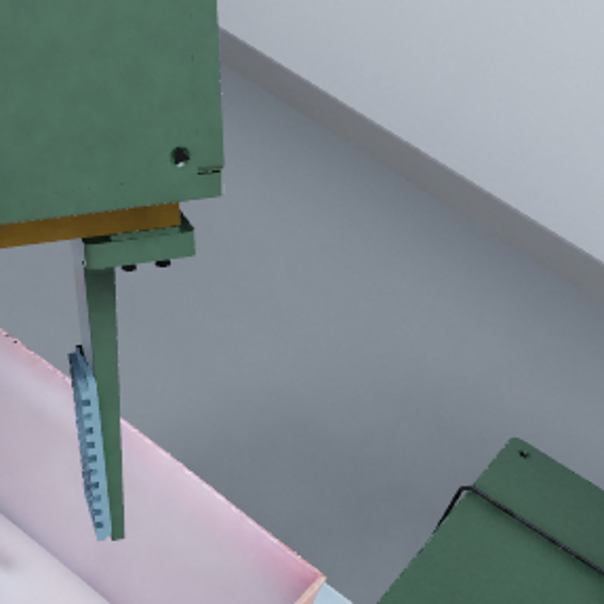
> Tell me how far into the scene the surface at (358, 489) sits, measured from the camera. Measure in feet. Round it.
5
> Is the surface at (415, 548) in excess of 2 feet from the lens?
Yes.
> Tell me how far it is between the surface at (358, 489) and the surface at (62, 472). Measure in feet. Round it.
3
> Which is the more distant of the surface at (398, 318) and the surface at (17, 535)?
surface at (398, 318)
> hey which is further back, the surface at (57, 537) or the surface at (173, 373)
surface at (173, 373)
> Any idea how far the surface at (398, 318) is from the surface at (57, 537), in feet? Round it.
4
> how about the surface at (62, 472), is it farther than 0.8 feet from the camera
Yes.
